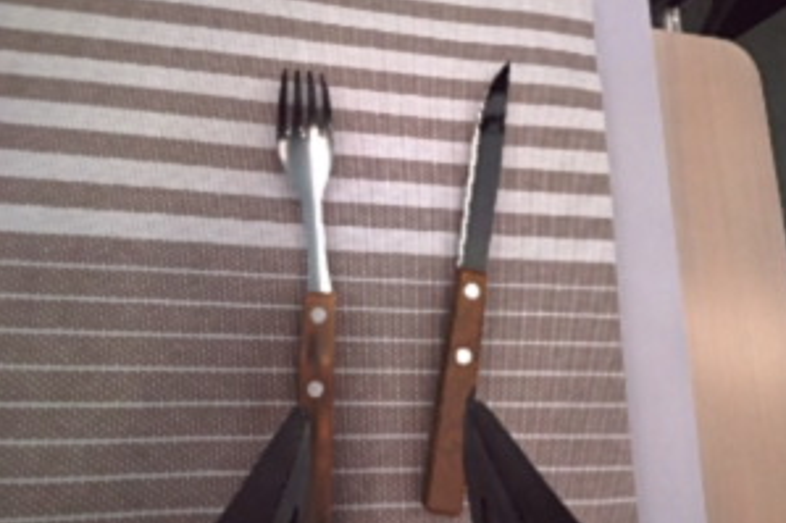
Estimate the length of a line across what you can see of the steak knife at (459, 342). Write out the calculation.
True size ≈ 19.0 cm
Edges: (440, 514), (489, 81)
Size in pixels = sqrt((489 - 440)^2 + (514 - 81)^2) = 436 px
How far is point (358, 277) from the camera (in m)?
0.174
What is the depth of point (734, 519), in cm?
20.4
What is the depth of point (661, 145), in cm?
21.4
